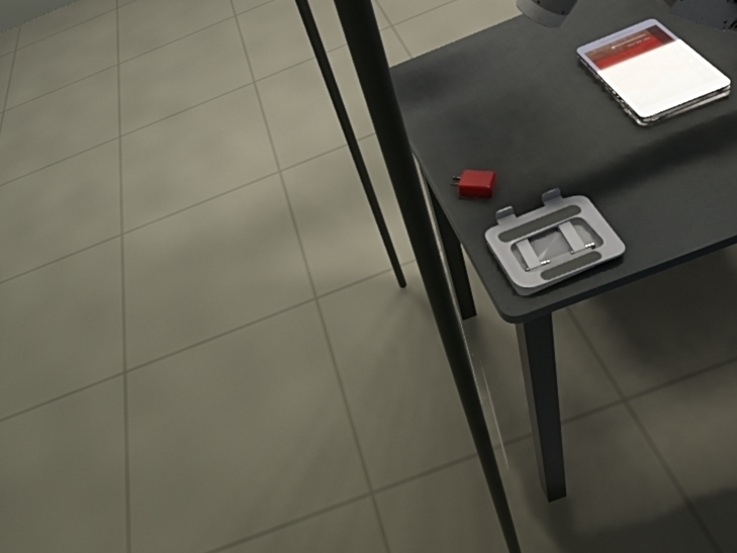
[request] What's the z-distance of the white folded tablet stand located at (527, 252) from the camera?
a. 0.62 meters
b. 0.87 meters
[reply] b. 0.87 meters
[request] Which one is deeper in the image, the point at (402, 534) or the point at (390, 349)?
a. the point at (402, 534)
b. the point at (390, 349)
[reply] b. the point at (390, 349)
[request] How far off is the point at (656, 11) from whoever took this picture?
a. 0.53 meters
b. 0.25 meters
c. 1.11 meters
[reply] c. 1.11 meters
